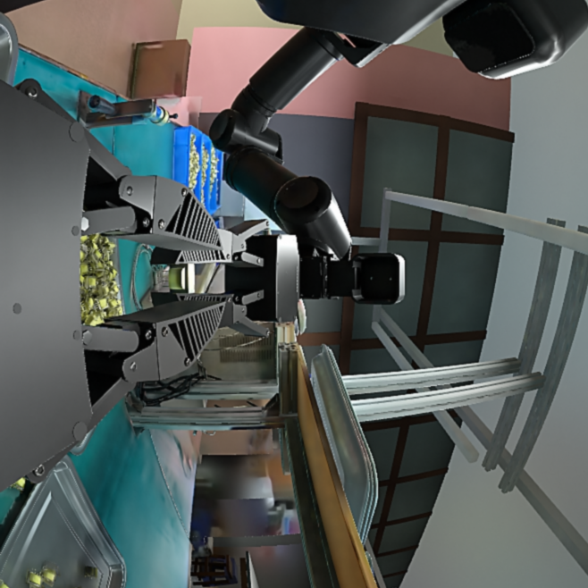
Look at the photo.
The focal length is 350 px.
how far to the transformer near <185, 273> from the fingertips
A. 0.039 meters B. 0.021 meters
B
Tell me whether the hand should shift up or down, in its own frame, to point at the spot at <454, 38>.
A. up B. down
A
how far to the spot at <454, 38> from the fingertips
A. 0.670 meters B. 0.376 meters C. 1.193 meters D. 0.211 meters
B
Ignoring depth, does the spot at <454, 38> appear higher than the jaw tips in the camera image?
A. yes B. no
A
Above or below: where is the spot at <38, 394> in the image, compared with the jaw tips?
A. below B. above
A
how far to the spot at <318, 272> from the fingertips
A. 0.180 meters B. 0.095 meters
A
